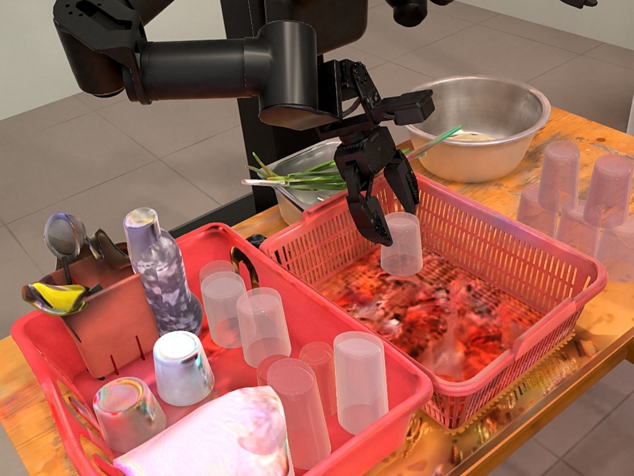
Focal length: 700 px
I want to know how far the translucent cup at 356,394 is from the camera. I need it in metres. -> 0.798 m
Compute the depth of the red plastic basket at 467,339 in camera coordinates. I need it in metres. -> 0.958 m
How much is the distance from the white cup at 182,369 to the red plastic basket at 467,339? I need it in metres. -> 0.385 m
